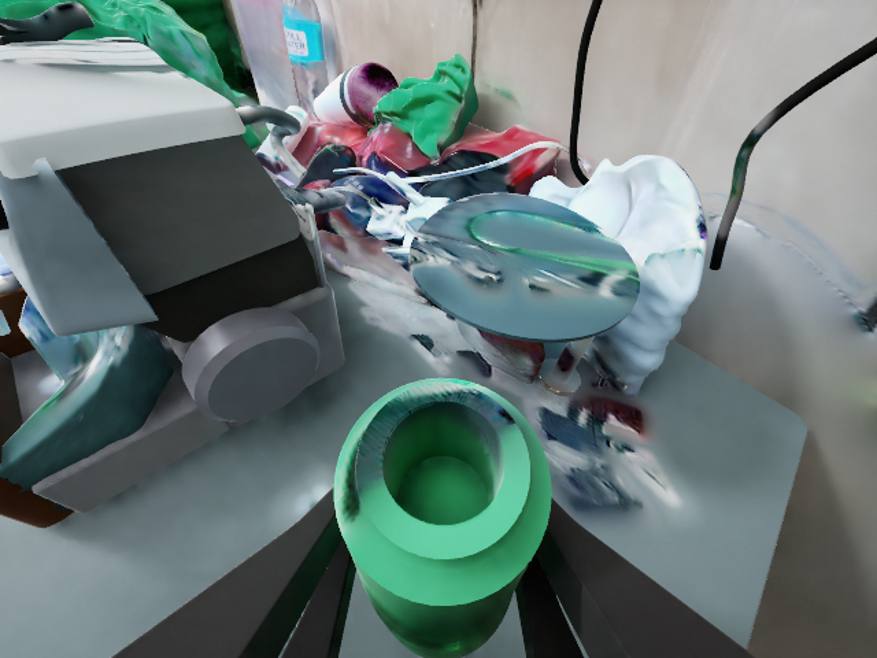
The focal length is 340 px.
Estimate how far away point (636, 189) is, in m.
0.279
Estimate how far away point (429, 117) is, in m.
0.376
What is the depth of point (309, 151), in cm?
54.9
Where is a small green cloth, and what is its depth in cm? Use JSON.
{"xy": [447, 89], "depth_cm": 36.1}
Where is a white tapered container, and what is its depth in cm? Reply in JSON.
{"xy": [333, 96], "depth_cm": 50.5}
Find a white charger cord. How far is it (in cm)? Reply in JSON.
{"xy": [404, 188], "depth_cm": 33.3}
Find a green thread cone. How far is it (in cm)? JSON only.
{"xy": [451, 485], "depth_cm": 7.6}
